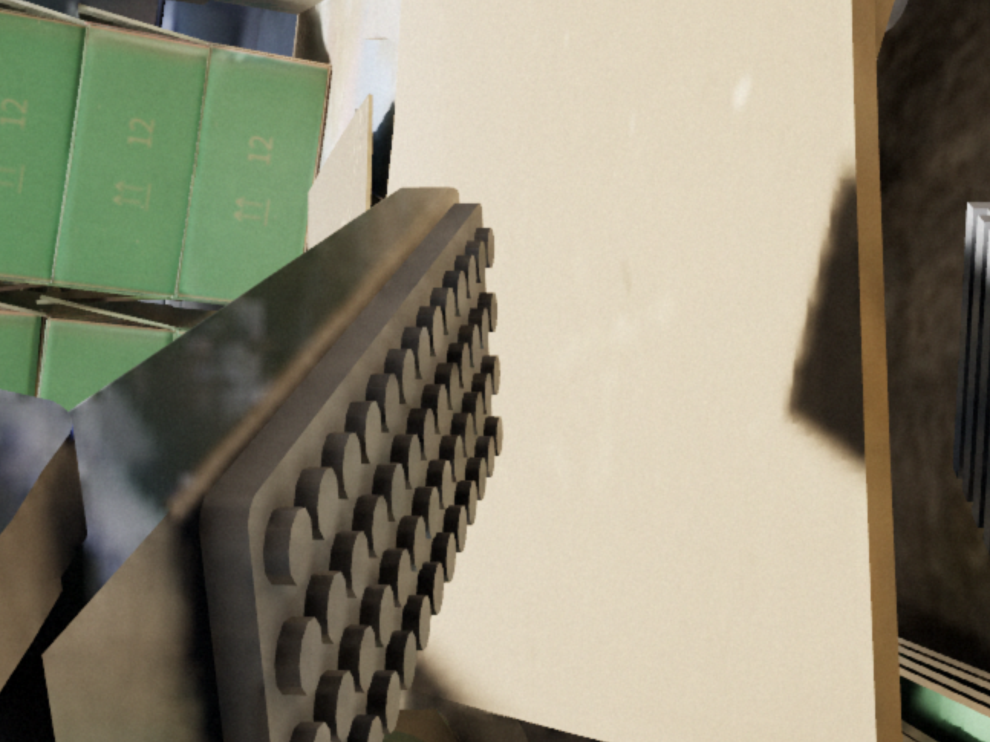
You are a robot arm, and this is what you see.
[request] How far off is the spot at pixel x=851, y=432 from the fingertips in each gripper direction (centimetres)?
[reply] Right 1.1 cm, down 1.2 cm and forward 1.1 cm.
